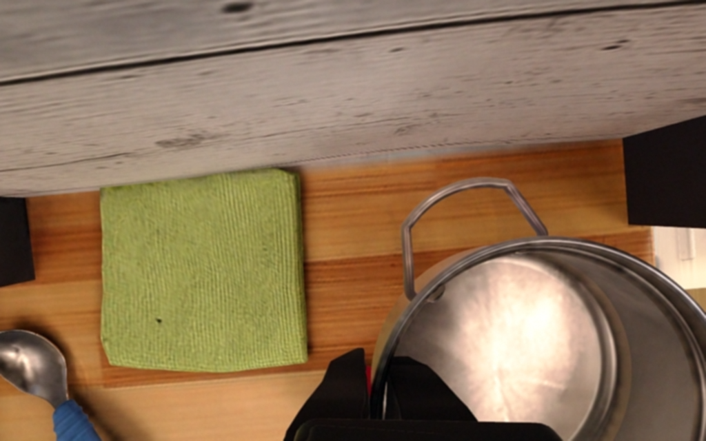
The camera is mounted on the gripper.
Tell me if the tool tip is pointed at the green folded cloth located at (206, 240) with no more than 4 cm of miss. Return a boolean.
false

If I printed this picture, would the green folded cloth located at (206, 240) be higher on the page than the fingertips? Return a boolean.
true

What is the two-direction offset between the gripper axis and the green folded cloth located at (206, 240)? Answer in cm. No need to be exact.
8 cm left / 4 cm up

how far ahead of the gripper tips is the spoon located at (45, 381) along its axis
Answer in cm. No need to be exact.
7 cm

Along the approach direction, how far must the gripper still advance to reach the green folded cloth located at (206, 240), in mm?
68 mm

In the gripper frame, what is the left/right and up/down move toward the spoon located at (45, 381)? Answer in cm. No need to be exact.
18 cm left / 4 cm down

